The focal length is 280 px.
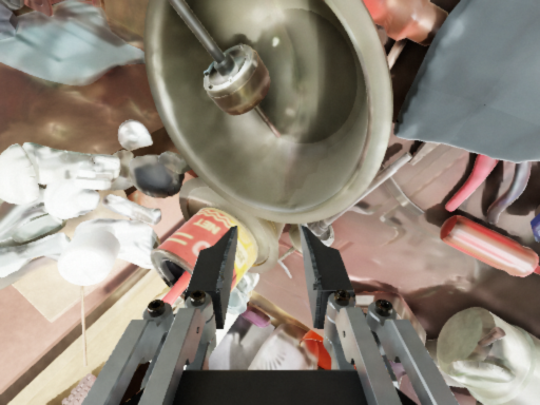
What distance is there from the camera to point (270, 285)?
46.0 centimetres

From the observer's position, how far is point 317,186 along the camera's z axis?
0.726 feet

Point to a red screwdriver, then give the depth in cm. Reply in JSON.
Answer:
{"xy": [485, 251], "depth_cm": 20.5}

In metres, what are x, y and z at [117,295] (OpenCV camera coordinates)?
(-0.254, 0.156, 0.460)

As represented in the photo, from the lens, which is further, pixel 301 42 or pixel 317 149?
pixel 317 149

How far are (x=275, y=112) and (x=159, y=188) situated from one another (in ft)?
0.551

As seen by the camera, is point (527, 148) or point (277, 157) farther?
point (277, 157)

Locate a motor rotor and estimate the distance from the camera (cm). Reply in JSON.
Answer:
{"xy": [236, 87], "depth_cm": 18.9}

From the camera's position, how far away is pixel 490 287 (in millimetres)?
251

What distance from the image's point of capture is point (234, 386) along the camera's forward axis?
6.8 cm

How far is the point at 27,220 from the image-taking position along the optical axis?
0.910ft

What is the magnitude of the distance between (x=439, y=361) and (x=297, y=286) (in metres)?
0.196

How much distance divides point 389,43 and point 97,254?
0.922 feet

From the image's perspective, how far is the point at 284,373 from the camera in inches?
2.81

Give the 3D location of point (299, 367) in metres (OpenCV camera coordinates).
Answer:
(0.055, 0.316, 0.527)

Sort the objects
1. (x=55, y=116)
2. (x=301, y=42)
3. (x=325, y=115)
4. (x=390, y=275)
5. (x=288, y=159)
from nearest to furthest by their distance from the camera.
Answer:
(x=301, y=42), (x=325, y=115), (x=288, y=159), (x=390, y=275), (x=55, y=116)

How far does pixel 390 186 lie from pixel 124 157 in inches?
12.59

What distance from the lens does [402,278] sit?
0.300 metres

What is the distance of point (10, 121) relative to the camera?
18.90 inches
